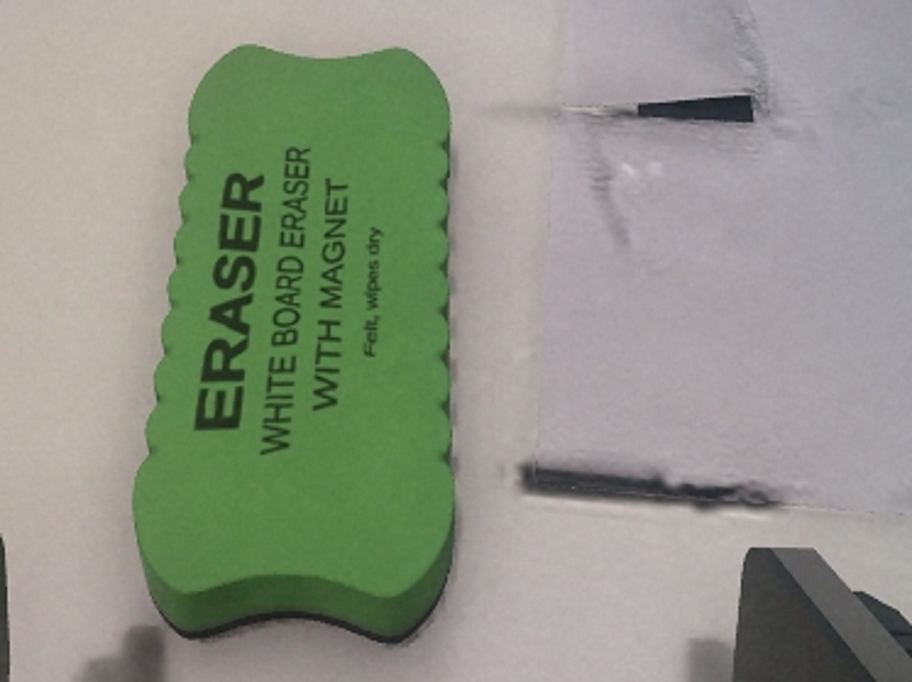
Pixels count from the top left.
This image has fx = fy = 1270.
What is the remaining forward travel for the fingers to reach the green eraser at [289, 299]? -> Roughly 3.3 inches ahead of the tips.
How much approach distance remains between the fingertips and the surface at [844, 358]? -> 3.9 inches ahead.
Gripper needs to go left or right to reach the green eraser at [289, 299]? -> My answer: left.
Which side of the fingers is the surface at [844, 358] on, and how far over? -> Roughly 3.6 inches to the right.
